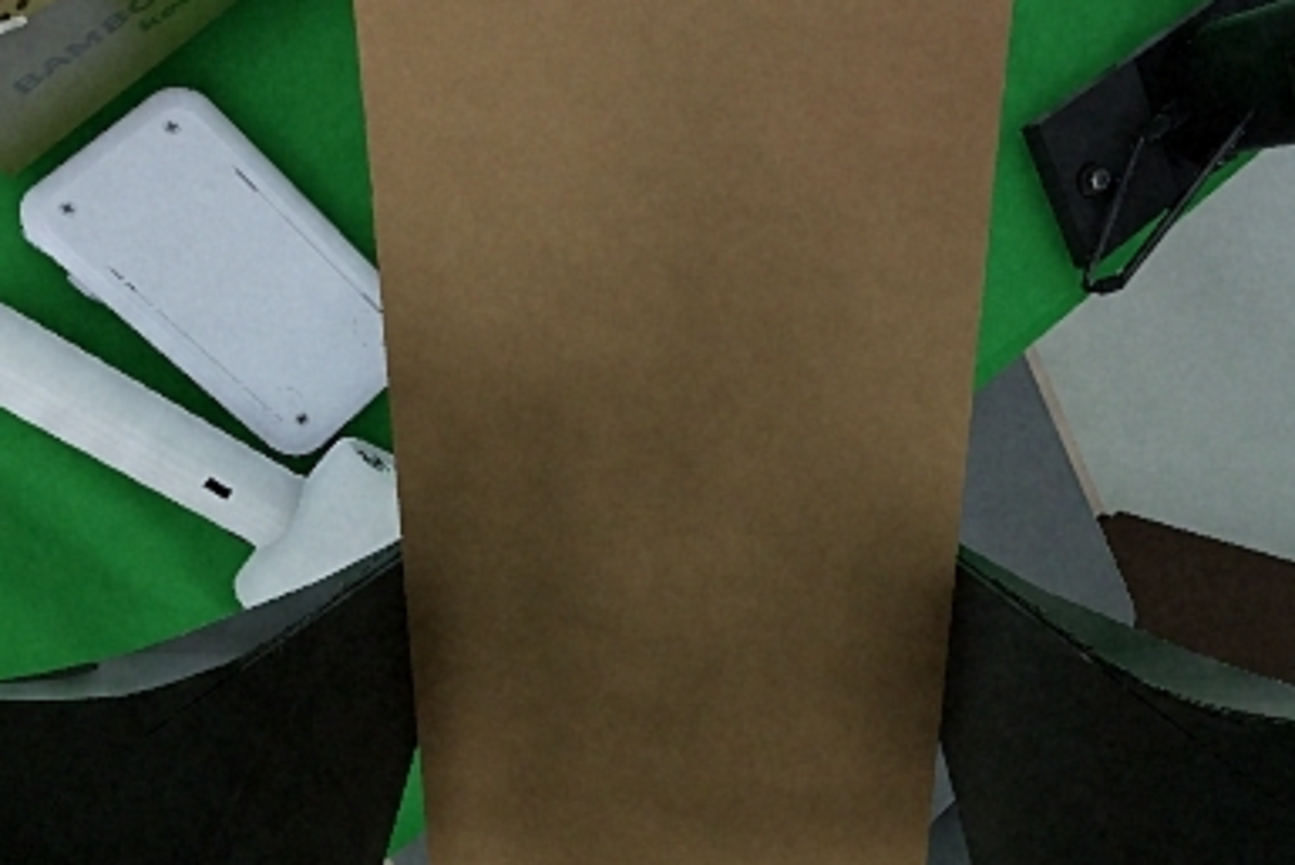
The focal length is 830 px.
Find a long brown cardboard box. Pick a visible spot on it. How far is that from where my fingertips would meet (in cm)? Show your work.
Where the fingertips would meet: at (680, 516), depth ≈ 14.4 cm
Long brown cardboard box: at (637, 755), depth ≈ 12.9 cm
Forward = object depth - fingertip depth = 12.9 - 14.4 = -1.5 cm
Right of the fingertips ≈ -0.7 cm
Down from the fingertips ≈ 3.5 cm
Total distance = √(forward² + right² + down²) = √((-1.5)² + (-0.7)² + 3.5²) = 3.9 cm
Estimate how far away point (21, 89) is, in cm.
21.2
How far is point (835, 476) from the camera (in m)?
0.117
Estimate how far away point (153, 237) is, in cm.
25.0
